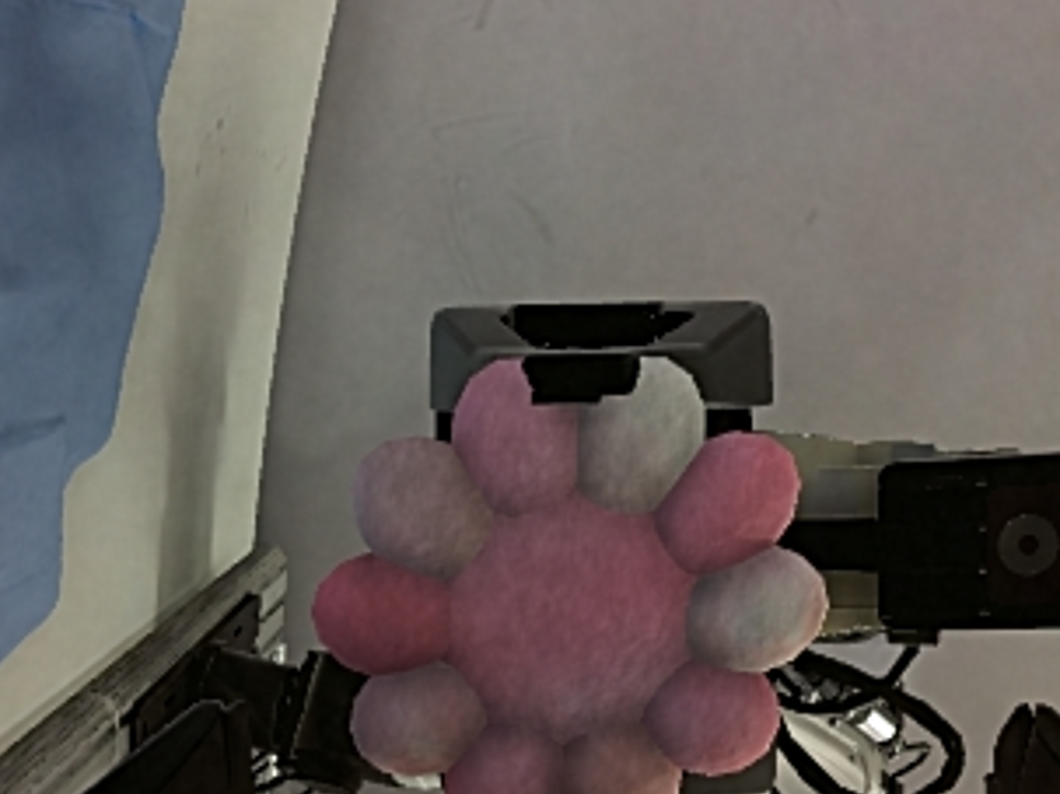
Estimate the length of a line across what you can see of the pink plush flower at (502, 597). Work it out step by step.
Actual size: about 6.4 cm
Edges: (315, 603), (825, 589)
Apparent size = sqrt((825 - 315)^2 + (603 - 589)^2) = 510 px
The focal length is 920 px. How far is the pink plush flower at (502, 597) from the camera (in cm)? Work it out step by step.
Depth = focal length * actual size / apparent size = 920 * 6.4 / 510 = 11.5 cm
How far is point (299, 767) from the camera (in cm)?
49.9
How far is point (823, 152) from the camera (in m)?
0.68
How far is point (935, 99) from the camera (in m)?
0.67
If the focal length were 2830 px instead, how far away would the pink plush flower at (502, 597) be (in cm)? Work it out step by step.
Depth = focal length * actual size / apparent size = 2830 * 6.4 / 510 = 35.5 cm
